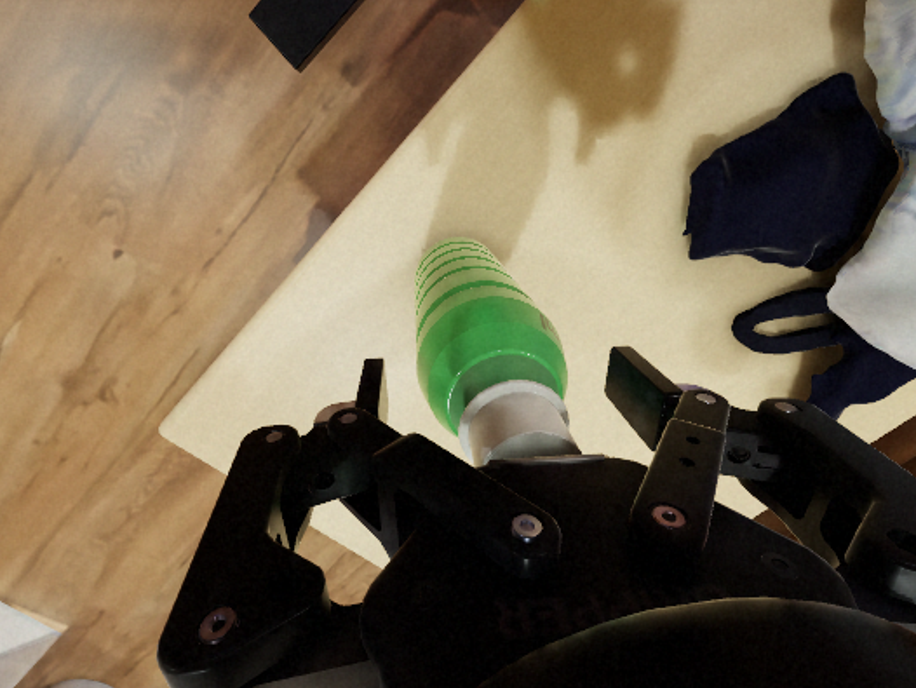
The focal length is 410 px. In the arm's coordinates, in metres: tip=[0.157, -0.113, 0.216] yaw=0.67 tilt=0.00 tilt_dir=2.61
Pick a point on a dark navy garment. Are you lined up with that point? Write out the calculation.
Dark navy garment: at (843, 171)
Where the gripper would land: (456, 273)
Offset right in the image ≈ 0.230 m
Offset up in the image ≈ 0.065 m
Image right, in the arm's axes = (cos(yaw), sin(yaw)) = (cos(0.67), sin(0.67)) = (0.784, 0.621)
Image up, in the arm's axes = (-sin(yaw), cos(yaw)) = (-0.621, 0.784)
Move = offset right × image right + offset up × image up = 0.230 × (0.784, 0.621) + 0.065 × (-0.621, 0.784) = (0.140, 0.194) m
Target = tip + move = (0.157, -0.113) + (0.140, 0.194) = (0.297, 0.081) m
Distance to move = √(0.140² + 0.194²) = 0.239 m
Lined up (within 0.02 m)? 0.239 ≥ 0.02, so no
